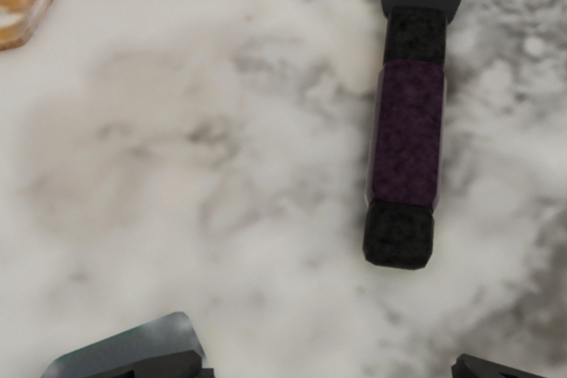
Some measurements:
- Are the gripper and the surface at (x=144, y=327) aligned to within 20 mm? Reply YES or NO.
- NO
- I want to know how far the black putty knife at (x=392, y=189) is from the camera.
- 168 mm
- I need the approach-axis distance from the fingertips to the surface at (x=144, y=327).
- 45 mm
